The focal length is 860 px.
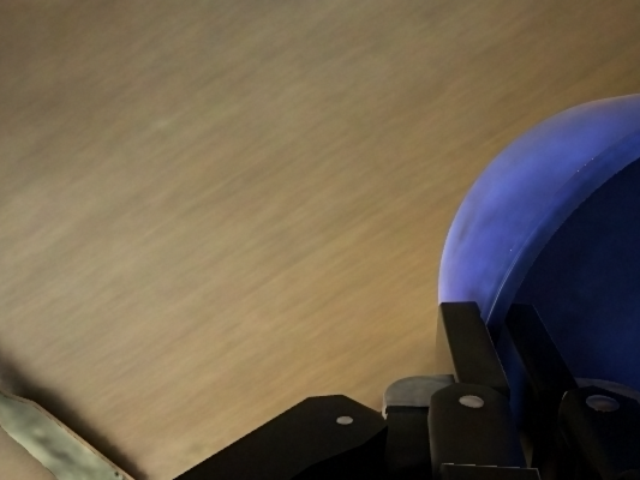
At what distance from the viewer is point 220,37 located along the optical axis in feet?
0.923

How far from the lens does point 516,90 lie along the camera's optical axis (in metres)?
0.305

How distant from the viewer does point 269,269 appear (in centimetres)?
31.7

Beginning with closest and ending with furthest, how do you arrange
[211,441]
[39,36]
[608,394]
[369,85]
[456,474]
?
[456,474]
[608,394]
[39,36]
[369,85]
[211,441]

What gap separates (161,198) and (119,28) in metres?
0.059

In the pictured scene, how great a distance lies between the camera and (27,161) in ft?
0.942

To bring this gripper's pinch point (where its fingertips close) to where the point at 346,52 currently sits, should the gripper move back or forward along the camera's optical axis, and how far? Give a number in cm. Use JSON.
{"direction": "forward", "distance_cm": 12.3}

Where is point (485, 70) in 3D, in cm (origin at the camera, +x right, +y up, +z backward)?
(5.8, 6.0, -30.0)

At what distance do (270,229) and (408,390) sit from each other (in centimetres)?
18.1

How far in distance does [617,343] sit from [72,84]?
0.185 meters

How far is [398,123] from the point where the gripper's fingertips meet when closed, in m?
0.149

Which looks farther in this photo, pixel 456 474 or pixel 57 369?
pixel 57 369

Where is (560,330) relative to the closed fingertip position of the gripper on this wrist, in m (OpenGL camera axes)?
(0.029, -0.001, -0.047)

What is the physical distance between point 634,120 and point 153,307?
0.667 feet

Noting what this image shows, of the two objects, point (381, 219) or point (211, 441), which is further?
point (211, 441)

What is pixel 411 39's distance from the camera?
292 mm

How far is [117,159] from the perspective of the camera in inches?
11.48

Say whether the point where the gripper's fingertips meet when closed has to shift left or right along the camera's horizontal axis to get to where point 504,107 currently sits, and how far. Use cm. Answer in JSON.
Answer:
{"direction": "right", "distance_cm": 3.5}

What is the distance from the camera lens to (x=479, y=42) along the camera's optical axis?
0.296 m

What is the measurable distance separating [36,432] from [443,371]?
0.703ft

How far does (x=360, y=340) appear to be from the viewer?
335 mm

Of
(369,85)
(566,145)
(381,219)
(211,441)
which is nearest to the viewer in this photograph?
(566,145)

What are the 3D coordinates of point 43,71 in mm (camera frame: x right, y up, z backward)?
(-88, 54, -277)

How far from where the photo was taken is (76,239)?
300mm

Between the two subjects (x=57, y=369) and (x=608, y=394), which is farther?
(x=57, y=369)

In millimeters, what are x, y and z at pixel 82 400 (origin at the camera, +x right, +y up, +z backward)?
(-90, -60, -325)

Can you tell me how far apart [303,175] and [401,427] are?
188mm
